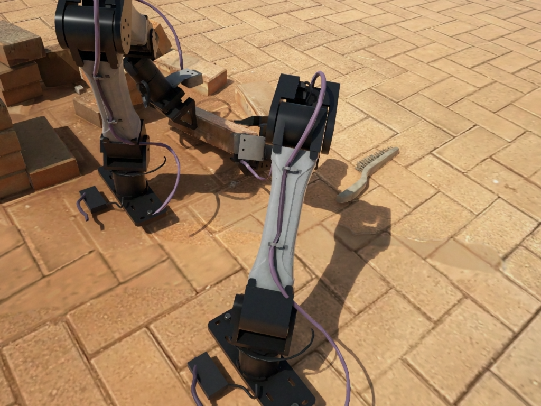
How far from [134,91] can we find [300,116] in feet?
2.15

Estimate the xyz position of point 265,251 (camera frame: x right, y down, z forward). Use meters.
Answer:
(-0.007, 0.066, 0.615)

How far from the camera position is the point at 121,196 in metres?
0.92

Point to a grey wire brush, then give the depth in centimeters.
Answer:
(352, 193), 101.3 centimeters

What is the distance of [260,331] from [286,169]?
8.81 inches

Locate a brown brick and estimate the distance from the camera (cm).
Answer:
[12,51], 109.9 cm

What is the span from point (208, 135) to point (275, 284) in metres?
0.55

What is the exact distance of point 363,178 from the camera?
3.461 ft

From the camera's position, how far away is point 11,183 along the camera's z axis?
936 millimetres

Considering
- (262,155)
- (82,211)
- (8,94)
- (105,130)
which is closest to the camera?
(105,130)

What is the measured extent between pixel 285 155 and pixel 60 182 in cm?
61.0

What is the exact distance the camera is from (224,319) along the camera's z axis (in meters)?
0.74

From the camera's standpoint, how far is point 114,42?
653mm

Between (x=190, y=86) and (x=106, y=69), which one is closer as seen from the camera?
(x=106, y=69)

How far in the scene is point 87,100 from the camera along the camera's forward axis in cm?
114.6

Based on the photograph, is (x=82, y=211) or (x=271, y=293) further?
(x=82, y=211)

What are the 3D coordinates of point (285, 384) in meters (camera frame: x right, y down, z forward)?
(0.021, 0.268, 0.670)

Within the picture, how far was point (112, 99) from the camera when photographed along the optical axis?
2.461 ft

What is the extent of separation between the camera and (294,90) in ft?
2.13
